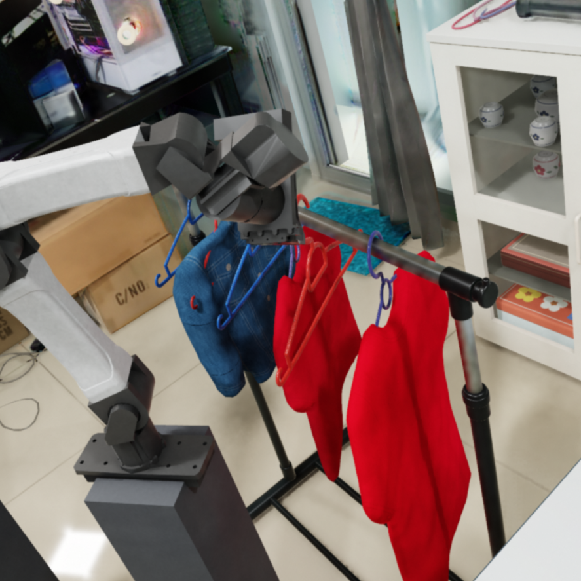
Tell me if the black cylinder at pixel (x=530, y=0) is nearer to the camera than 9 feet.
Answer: Yes.
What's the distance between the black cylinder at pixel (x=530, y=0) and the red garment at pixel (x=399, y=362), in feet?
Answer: 3.0
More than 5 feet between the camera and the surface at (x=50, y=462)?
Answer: Yes.
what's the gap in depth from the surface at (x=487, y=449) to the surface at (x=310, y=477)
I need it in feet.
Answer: 3.0
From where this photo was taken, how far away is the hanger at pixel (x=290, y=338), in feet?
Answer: 3.2
